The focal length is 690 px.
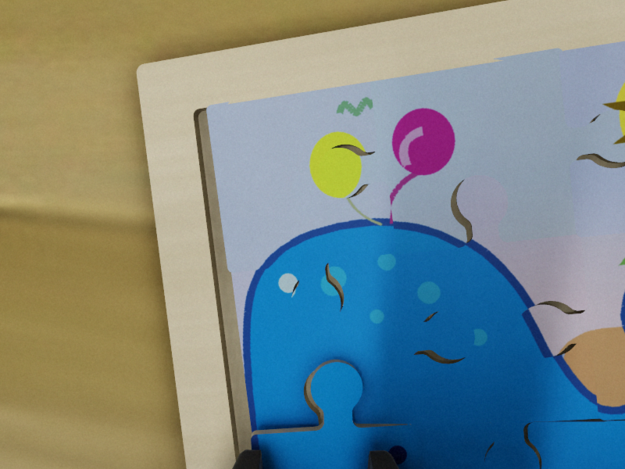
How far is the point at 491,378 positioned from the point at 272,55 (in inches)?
2.56

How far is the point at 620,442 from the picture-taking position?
10.9 cm

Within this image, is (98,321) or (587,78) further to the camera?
(98,321)

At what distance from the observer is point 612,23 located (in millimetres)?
107

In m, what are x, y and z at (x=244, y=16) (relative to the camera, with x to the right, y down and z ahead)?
(-0.012, -0.039, 0.123)

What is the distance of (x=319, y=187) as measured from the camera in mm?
116

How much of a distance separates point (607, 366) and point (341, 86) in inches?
2.45

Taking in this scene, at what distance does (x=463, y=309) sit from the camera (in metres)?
0.113

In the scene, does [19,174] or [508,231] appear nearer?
[508,231]

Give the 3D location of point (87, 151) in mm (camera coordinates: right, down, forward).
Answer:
(-42, -16, 130)

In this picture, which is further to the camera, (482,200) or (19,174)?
(19,174)

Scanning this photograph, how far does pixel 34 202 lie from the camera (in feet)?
0.433

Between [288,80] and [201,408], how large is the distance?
0.194 feet

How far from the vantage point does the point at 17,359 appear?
0.134m

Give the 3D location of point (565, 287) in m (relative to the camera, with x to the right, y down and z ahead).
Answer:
(0.040, 0.008, 0.110)

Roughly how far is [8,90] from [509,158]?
0.094m

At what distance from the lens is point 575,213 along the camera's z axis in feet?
0.358

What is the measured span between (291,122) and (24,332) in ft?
0.221

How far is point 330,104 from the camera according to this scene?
11.5 centimetres

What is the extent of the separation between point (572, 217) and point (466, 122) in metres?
0.022

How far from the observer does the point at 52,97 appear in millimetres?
130
